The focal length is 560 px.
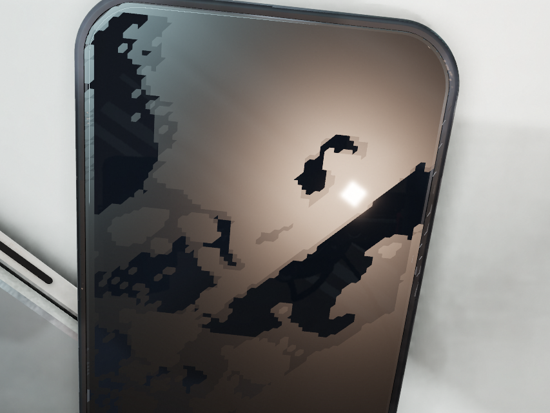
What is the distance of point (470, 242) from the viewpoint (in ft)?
0.462

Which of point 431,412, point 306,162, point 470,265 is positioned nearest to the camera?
point 306,162

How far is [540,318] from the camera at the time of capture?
147mm

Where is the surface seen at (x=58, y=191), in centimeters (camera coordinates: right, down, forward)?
(-6.0, -0.4, 15.6)

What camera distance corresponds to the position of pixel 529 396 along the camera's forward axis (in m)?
0.158

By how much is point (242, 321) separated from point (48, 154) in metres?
0.070

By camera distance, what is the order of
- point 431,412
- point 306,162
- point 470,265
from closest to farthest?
point 306,162 < point 470,265 < point 431,412

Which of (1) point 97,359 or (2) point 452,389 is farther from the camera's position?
(2) point 452,389

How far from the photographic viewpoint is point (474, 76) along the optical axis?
4.85 inches

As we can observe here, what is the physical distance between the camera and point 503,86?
0.123 meters

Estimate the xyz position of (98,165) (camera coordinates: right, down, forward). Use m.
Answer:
(-0.039, -0.009, 0.124)

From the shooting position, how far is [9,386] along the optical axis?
0.161 m

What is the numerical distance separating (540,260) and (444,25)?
0.064 metres

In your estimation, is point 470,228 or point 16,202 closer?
point 470,228

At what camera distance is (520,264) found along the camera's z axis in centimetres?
14.1

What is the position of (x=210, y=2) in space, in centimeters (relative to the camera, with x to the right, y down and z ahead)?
(-1.3, -4.1, 11.2)

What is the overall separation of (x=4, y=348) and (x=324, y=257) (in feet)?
0.308

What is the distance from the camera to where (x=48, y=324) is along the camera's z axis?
14.8 centimetres

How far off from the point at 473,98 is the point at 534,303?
0.059 m

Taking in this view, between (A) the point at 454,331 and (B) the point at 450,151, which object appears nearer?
(B) the point at 450,151

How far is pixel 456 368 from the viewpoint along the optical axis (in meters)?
0.158

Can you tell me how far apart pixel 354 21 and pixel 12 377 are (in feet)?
0.438

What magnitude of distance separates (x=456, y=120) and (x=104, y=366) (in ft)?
0.341
